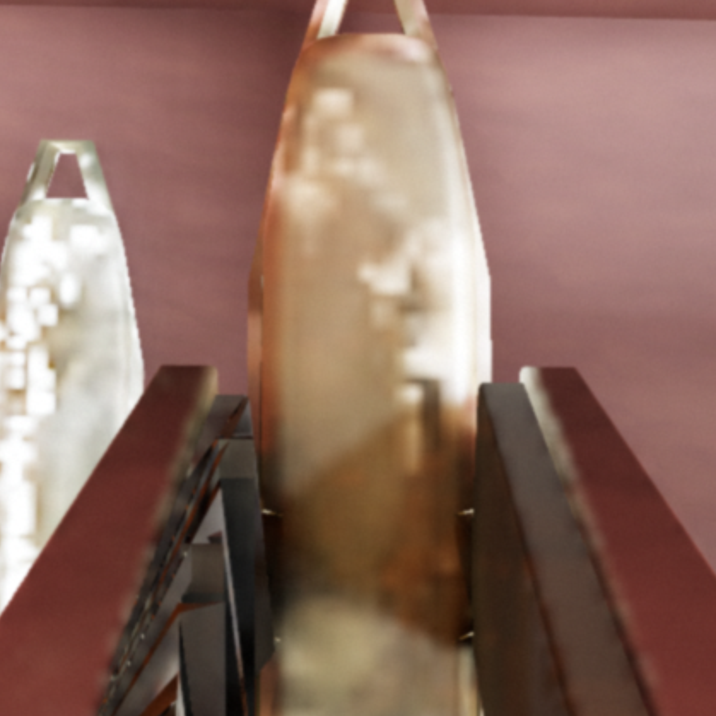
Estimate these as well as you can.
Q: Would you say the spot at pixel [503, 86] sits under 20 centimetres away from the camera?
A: Yep.
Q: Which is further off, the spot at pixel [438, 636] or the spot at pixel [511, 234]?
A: The spot at pixel [511, 234].
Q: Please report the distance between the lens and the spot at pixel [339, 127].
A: Approximately 9.2 centimetres.
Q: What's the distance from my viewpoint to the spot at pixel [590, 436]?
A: Approximately 7.2 centimetres.
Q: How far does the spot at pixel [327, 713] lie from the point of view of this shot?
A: Approximately 8.4 centimetres.
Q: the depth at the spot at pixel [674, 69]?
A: Approximately 14.5 centimetres.
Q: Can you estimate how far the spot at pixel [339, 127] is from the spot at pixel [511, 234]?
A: Approximately 5.4 centimetres.
